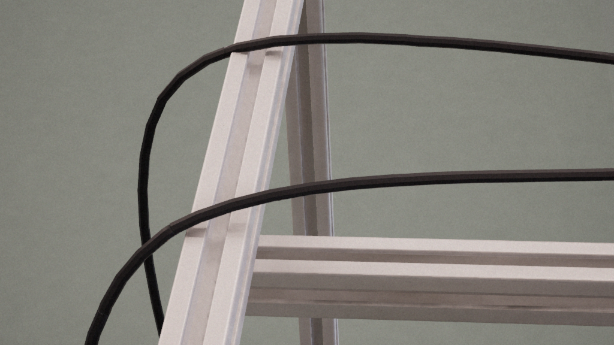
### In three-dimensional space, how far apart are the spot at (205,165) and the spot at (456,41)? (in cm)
10.5 centimetres

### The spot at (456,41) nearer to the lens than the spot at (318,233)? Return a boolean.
True

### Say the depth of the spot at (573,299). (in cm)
49.2 centimetres

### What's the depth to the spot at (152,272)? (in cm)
64.2 centimetres

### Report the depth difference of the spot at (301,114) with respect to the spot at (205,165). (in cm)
24.6 centimetres

